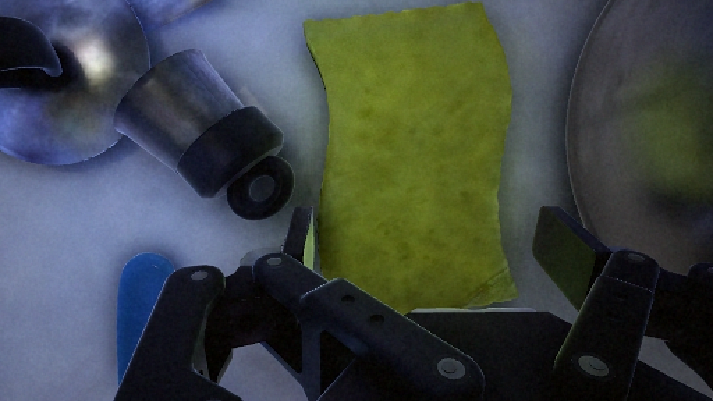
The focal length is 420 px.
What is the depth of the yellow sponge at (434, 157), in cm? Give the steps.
Real size: about 6.7 cm
Endpoints: (325, 165), (503, 153)
Apparent size = sqrt((503 - 325)^2 + (165 - 153)^2) = 178 px
Depth = focal length * real size / apparent size = 420 * 6.7 / 178 = 15.8 cm
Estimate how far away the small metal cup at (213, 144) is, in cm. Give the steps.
Real size: about 6.3 cm
Endpoints: (143, 74), (279, 210)
Apparent size = sqrt((279 - 143)^2 + (210 - 74)^2) = 192 px
Depth = focal length * real size / apparent size = 420 * 6.3 / 192 = 13.8 cm
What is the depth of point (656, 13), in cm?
13.6
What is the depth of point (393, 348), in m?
0.079
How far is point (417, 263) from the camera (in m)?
0.159
